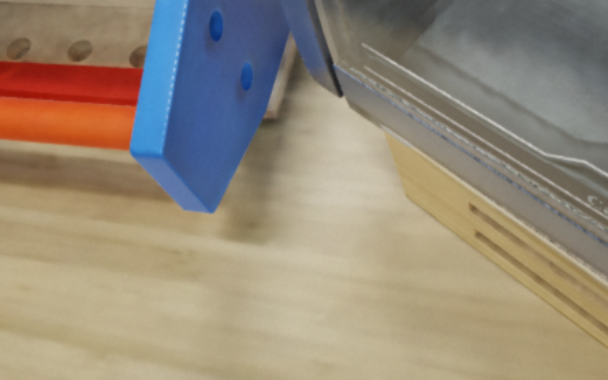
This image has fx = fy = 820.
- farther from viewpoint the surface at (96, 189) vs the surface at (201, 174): the surface at (96, 189)
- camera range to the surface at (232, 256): 390 millimetres
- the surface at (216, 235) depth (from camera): 397 millimetres
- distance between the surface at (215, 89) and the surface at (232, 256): 83 millimetres
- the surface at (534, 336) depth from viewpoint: 335 millimetres
